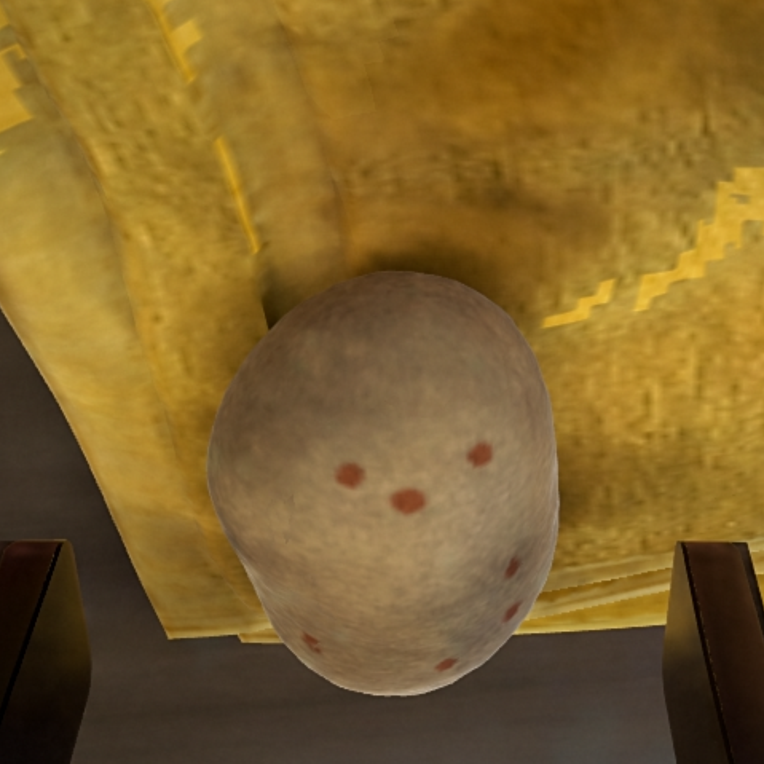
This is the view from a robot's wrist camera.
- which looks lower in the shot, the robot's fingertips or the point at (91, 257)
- In the shot, the robot's fingertips appear lower than the point at (91, 257).
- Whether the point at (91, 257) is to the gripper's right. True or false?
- false
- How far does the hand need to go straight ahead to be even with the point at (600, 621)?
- About 5.4 cm, forward only.
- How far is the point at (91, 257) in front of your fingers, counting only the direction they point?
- Approximately 3.0 cm.
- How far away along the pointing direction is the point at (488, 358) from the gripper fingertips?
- About 0.8 cm, forward only.
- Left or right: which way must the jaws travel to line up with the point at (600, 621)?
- Right, no doubt.
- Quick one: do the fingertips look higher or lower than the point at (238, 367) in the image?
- In the image, the fingertips appear lower than the point at (238, 367).
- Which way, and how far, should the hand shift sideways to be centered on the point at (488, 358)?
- From here, 1.3 cm to the right.
